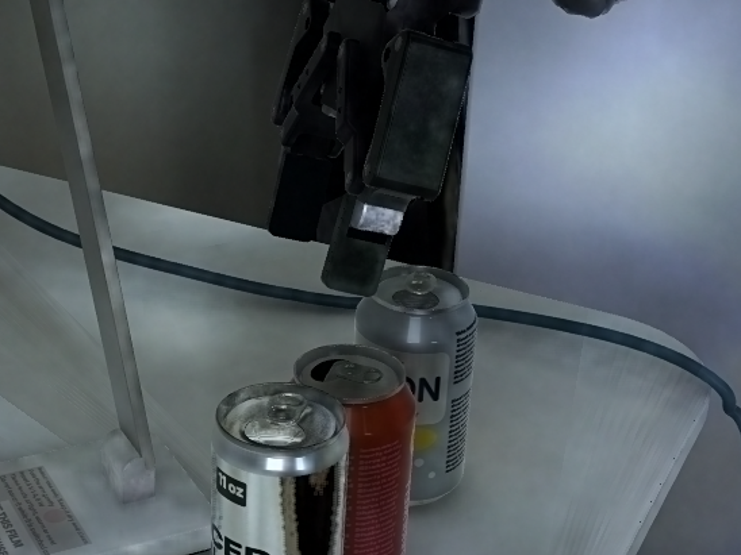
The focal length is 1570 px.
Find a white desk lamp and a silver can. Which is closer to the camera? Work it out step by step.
White desk lamp: pixel (61, 519), depth ~ 81.1 cm
Silver can: pixel (306, 447), depth ~ 62.7 cm
Depths: 62.7 < 81.1
Closer: silver can
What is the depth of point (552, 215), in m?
1.713
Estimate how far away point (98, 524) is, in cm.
80.9
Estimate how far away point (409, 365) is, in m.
0.820
